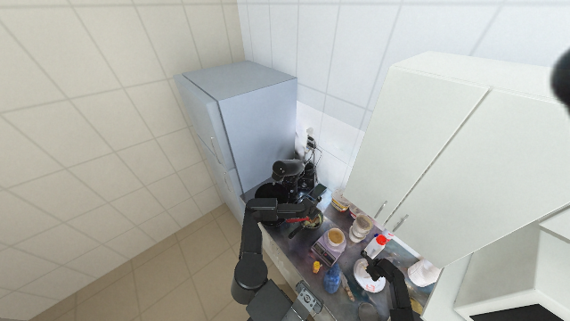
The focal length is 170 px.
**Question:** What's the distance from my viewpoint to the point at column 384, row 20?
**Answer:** About 0.687 metres

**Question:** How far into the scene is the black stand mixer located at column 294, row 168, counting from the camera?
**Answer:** About 1.110 metres

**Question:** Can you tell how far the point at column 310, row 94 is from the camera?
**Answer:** About 1.159 metres

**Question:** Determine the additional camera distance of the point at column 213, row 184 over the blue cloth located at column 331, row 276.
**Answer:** About 1.115 metres

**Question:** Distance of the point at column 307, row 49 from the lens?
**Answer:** About 1.021 metres

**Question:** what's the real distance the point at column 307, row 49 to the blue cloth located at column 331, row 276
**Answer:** About 1.328 metres

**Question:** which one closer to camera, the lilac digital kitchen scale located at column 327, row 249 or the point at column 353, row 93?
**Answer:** The point at column 353, row 93

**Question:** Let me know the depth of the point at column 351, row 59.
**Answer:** About 0.853 metres

